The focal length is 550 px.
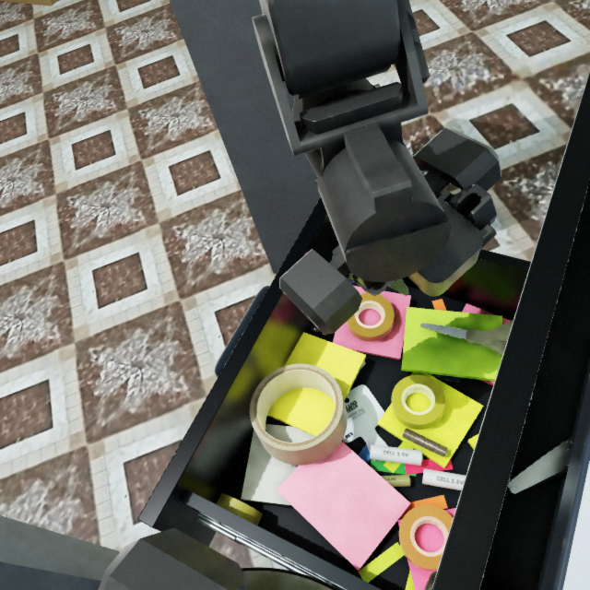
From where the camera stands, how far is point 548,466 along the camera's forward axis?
25.5cm

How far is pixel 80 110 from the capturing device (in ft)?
4.262

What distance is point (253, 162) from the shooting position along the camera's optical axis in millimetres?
705

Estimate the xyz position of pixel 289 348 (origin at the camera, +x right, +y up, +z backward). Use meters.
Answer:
(-0.006, -0.059, -0.600)

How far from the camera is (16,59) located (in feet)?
4.852

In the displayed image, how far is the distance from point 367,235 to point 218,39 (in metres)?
0.380

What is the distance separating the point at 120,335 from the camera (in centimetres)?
93.0

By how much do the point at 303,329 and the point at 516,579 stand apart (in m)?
0.401

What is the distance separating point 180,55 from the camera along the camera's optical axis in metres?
1.347

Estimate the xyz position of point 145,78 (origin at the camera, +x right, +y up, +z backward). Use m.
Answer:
(-0.362, 0.523, -1.321)

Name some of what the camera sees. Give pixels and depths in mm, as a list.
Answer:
- large cream tape roll (335, 432): 505 mm
- small yellow tape roll (434, 393): 546 mm
- grey scissors (480, 338): 569 mm

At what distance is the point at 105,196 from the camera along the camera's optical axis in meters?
1.120

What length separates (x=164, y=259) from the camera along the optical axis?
3.291ft

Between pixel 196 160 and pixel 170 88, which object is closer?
pixel 196 160

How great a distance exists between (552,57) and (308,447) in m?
1.019

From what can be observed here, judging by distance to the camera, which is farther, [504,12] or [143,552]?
[504,12]

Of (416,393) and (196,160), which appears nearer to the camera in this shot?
(416,393)

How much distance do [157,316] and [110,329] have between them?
8.4cm
